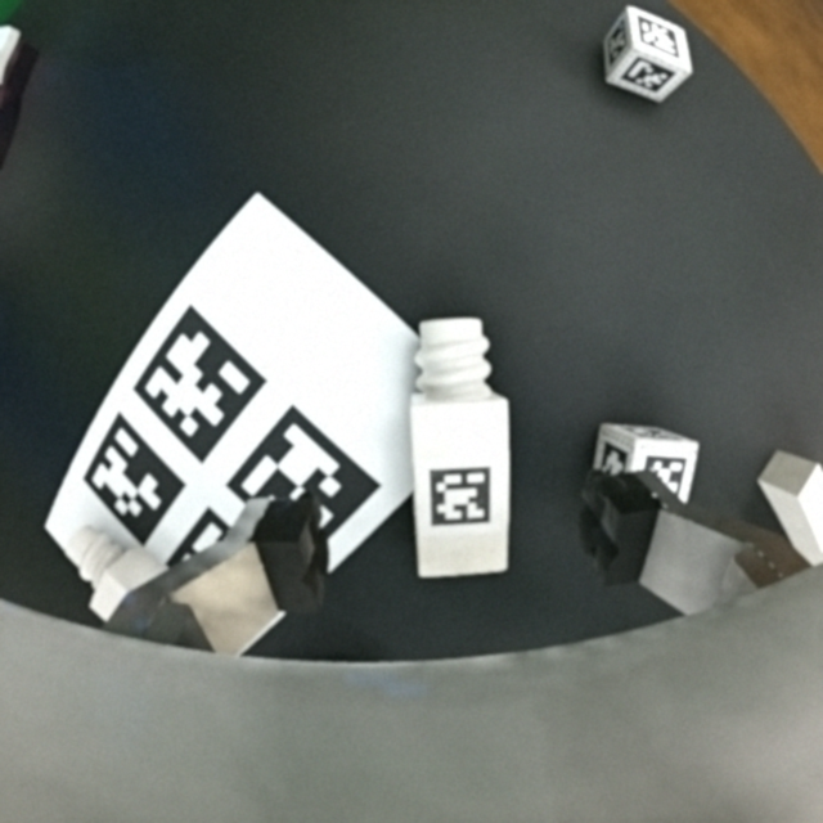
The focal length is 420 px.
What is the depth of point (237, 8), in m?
0.127
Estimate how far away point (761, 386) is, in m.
0.156
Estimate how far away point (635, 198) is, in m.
0.144
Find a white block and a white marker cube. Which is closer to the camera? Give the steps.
White block: pixel (441, 479), depth ≈ 12.9 cm
White marker cube: pixel (634, 53), depth ≈ 10.9 cm
Comparison: 10.9 < 12.9
Answer: white marker cube
